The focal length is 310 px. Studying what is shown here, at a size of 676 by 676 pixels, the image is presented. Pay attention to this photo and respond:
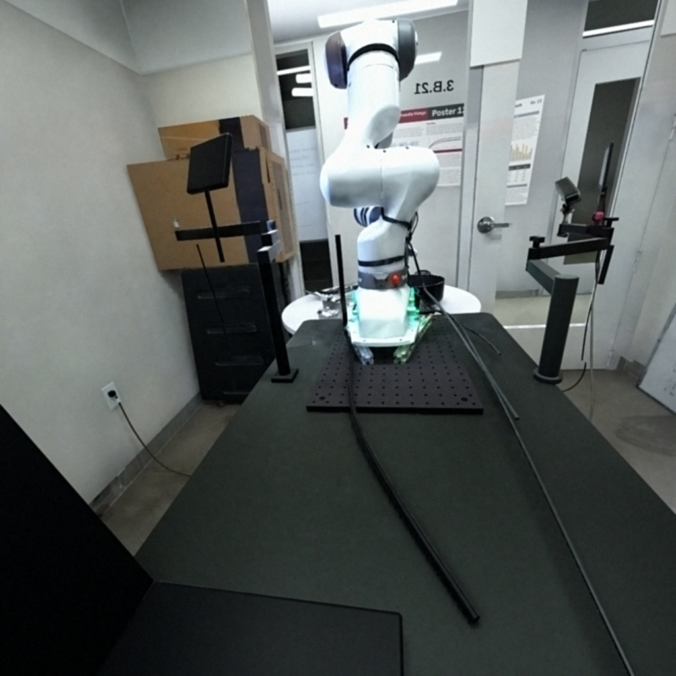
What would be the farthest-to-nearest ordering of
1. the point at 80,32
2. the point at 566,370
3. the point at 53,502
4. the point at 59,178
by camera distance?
1. the point at 566,370
2. the point at 80,32
3. the point at 59,178
4. the point at 53,502

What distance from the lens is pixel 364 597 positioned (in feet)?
0.955

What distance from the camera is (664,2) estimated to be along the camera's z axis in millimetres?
1354

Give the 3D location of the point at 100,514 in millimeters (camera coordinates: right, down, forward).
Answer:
(-1054, 784, 1360)

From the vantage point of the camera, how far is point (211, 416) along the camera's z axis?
1985mm

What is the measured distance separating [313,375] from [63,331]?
119.9cm

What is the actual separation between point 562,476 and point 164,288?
2000mm

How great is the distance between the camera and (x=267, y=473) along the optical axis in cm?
44.1

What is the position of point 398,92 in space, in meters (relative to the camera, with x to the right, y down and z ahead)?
(0.124, -0.505, 0.629)

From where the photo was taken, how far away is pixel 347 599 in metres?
0.291

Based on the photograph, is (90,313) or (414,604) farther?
(90,313)

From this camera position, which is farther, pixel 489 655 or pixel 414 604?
pixel 414 604

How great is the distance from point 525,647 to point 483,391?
377mm

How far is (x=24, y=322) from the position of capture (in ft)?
3.628

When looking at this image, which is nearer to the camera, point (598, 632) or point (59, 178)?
point (598, 632)

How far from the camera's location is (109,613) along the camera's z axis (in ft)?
0.858

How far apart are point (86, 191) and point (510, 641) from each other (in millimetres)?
1904

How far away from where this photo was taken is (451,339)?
2.498 feet

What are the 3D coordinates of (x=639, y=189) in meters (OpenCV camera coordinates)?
(1.604, -0.789, 1.631)

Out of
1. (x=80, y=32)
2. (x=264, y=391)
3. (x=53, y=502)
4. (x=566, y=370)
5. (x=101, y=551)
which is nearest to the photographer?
(x=53, y=502)

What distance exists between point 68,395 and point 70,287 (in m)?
0.446

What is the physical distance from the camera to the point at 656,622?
255 millimetres

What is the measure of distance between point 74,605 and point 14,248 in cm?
136.8
